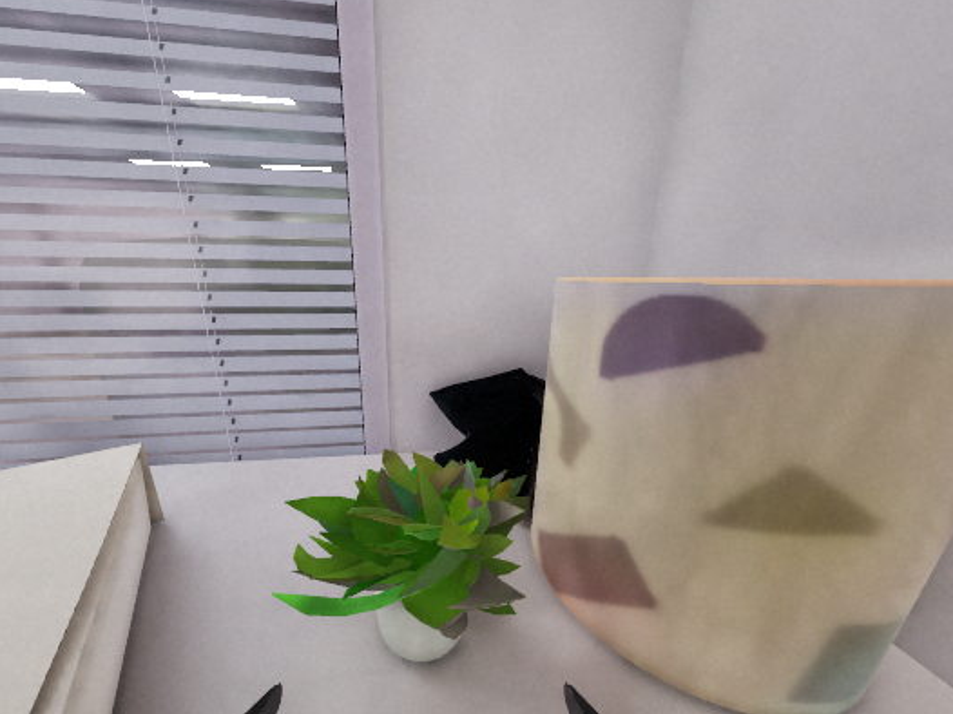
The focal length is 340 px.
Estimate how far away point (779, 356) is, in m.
0.114
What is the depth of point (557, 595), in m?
0.213
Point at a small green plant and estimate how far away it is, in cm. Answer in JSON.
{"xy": [408, 539], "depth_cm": 16.2}
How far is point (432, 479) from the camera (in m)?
0.162
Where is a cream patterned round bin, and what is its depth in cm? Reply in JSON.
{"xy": [770, 553], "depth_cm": 13.1}
